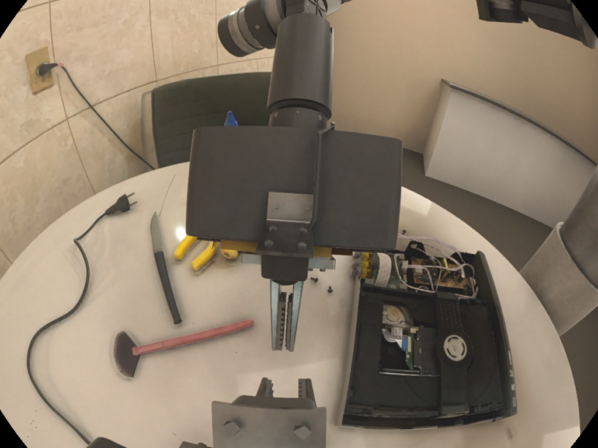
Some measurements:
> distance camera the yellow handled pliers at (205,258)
0.292 m
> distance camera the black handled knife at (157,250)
0.302 m
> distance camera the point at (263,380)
0.118 m
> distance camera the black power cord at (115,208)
0.355 m
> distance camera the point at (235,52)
0.205 m
